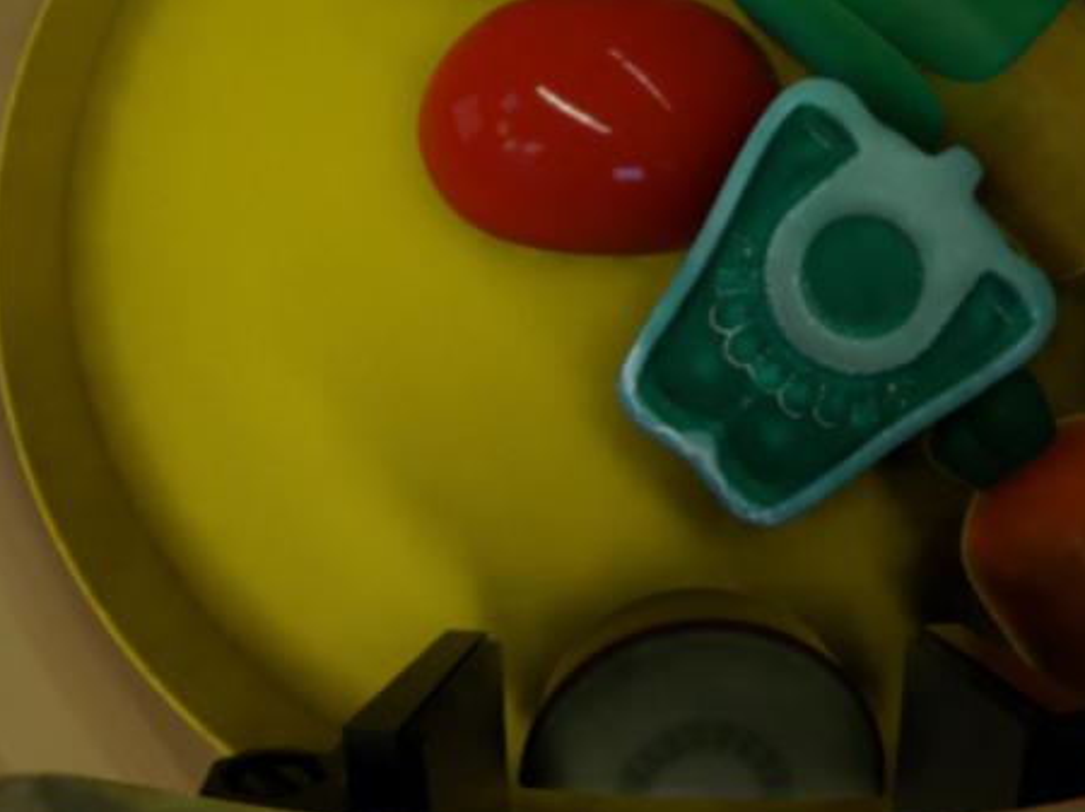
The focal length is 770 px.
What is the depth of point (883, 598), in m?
0.117
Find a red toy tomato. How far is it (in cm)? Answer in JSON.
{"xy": [652, 121], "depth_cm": 9.7}
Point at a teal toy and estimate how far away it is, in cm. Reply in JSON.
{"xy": [751, 367], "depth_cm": 10.3}
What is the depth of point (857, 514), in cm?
11.8
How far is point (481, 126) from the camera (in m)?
0.100
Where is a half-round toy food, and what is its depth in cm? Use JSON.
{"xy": [777, 687], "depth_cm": 9.5}
